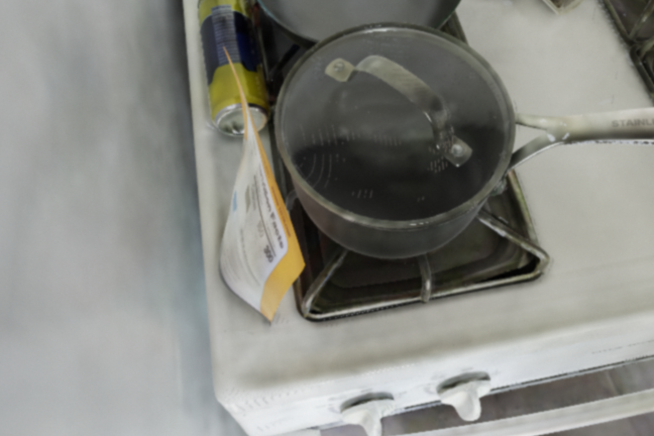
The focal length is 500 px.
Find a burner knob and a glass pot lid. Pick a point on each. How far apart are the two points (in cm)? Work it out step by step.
Burner knob: at (373, 411), depth ≈ 42.8 cm
Glass pot lid: at (380, 91), depth ≈ 34.9 cm
Difference in the image plane ≈ 25.5 cm
Depth difference = 42.8 - 34.9 = 7.9 cm
Straight-line distance = √(difference in the image plane² + depth difference²) = √(25.5² + 7.9²) = 26.7 cm
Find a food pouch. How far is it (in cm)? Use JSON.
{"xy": [260, 284], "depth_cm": 32.8}
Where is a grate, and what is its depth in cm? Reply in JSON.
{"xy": [642, 19], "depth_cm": 51.5}
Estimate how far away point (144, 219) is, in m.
0.399
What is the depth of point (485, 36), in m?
0.551
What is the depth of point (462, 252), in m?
0.464
